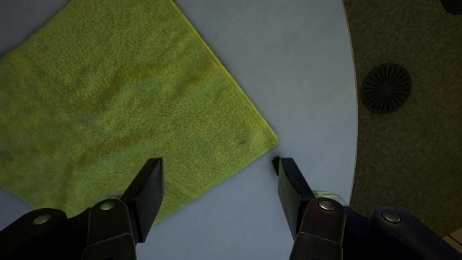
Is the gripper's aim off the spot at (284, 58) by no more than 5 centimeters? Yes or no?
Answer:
No
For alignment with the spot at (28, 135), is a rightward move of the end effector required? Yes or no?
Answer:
No
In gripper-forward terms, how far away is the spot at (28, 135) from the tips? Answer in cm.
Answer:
Around 19.5 centimeters
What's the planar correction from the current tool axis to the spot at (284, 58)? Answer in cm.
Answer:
Right: 7.8 centimeters, then up: 4.7 centimeters
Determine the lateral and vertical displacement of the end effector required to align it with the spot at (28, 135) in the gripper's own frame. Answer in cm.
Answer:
Left: 27.4 centimeters, then down: 5.3 centimeters
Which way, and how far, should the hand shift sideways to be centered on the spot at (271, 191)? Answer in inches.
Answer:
Right: 2.7 inches
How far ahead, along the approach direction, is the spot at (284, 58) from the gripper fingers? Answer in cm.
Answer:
Around 22.3 centimeters
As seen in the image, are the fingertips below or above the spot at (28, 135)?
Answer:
Below
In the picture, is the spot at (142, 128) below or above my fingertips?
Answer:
Above
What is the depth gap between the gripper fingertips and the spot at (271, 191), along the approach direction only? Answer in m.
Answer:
Around 0.205 meters
